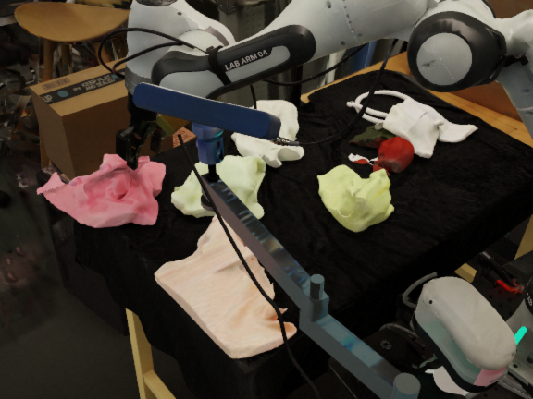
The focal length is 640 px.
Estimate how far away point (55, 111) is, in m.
1.770
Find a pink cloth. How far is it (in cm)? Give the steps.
Location: (119, 189)
Edge pixels: (37, 191), (160, 191)
Size in pixels = 160 - 37 = 123 px
Physical size: about 27.1 cm
Distance = focal length * physical size / size in pixels = 640 * 27.1 / 123 = 141.0 cm
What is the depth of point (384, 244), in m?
1.285
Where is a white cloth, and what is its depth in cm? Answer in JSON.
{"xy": [424, 127], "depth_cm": 150.3}
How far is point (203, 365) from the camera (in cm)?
115.8
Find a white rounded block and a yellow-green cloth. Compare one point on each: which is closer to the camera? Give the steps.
White rounded block: at (456, 337), depth: about 94.5 cm
Yellow-green cloth: at (367, 199), depth: about 127.1 cm
Depths: 94.5 < 127.1
Closer: white rounded block
